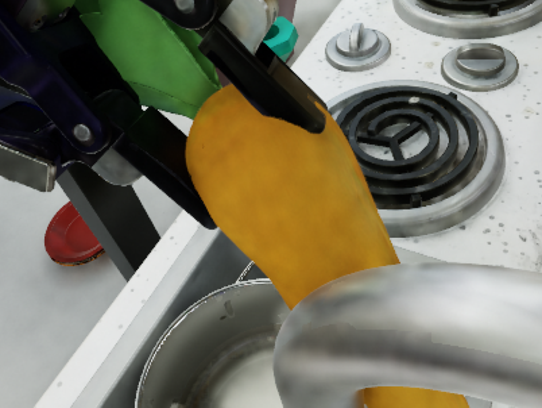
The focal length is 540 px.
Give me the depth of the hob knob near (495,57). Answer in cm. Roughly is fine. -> About 39cm from the camera.
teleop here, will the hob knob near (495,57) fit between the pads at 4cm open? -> yes
